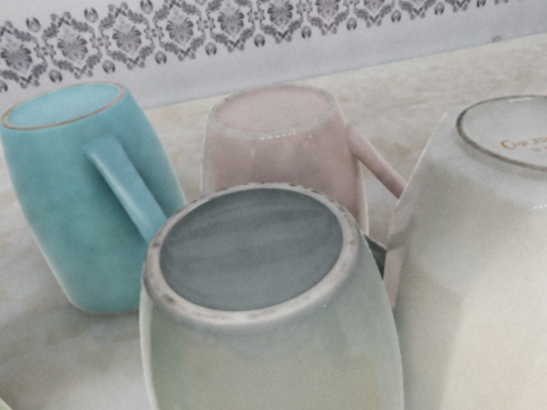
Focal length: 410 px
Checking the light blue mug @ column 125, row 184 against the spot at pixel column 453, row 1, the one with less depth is the light blue mug @ column 125, row 184.
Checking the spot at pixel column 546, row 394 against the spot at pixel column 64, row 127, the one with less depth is the spot at pixel column 546, row 394.
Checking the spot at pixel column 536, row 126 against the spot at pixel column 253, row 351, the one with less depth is the spot at pixel column 253, row 351.
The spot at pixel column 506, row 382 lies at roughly 11.4cm from the camera.
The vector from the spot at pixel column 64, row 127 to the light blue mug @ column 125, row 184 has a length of 3.4cm.
